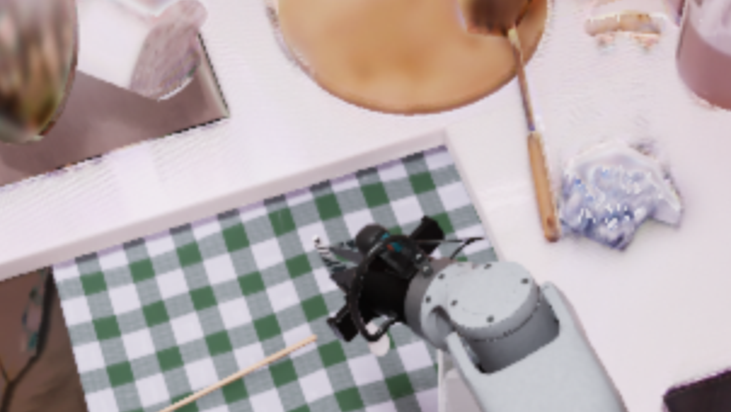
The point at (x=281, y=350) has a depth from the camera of 188 cm.
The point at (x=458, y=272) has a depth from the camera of 144 cm.
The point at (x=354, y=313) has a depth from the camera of 145 cm.
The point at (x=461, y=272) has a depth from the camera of 144 cm.
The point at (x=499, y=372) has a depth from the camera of 136 cm.
